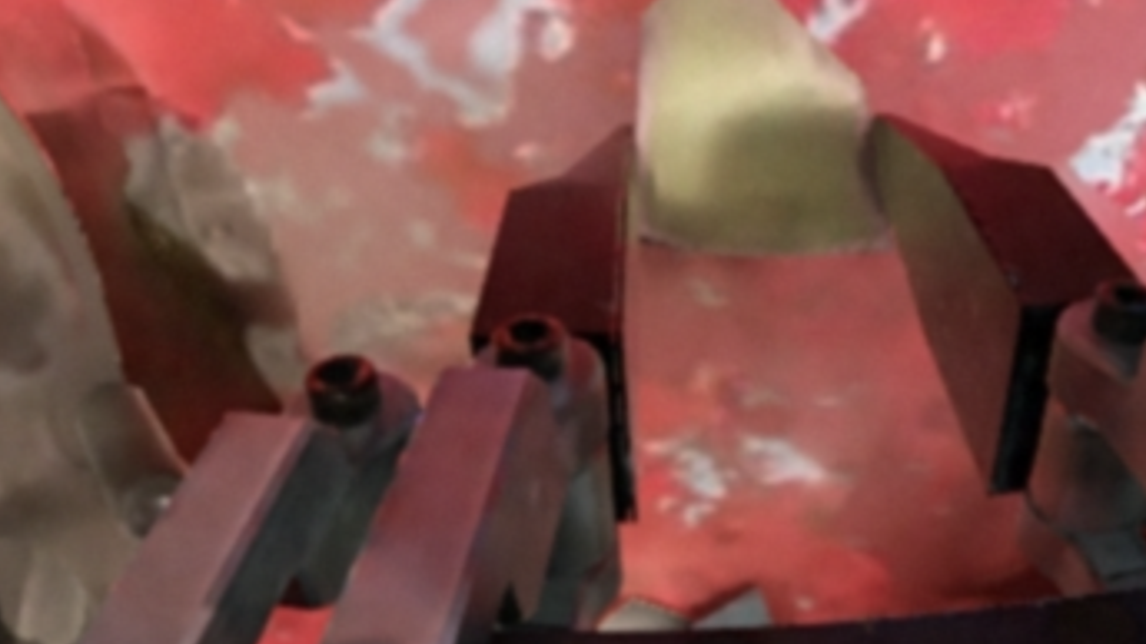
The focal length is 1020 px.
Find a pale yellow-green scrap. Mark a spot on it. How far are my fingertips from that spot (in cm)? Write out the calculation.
Where the fingertips would meet: pixel (755, 138), depth ≈ 13.5 cm
Pale yellow-green scrap: pixel (768, 147), depth ≈ 13.0 cm
Forward = object depth - fingertip depth = 13.0 - 13.5 = -0.5 cm
Right of the fingertips ≈ 0.1 cm
Down from the fingertips ≈ 0.1 cm
Straight-line distance = √(forward² + right² + down²) = √((-0.5)² + 0.1² + 0.1²) = 0.5 cm
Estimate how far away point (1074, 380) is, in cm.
7.0
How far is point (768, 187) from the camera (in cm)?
13.1
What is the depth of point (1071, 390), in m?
0.070
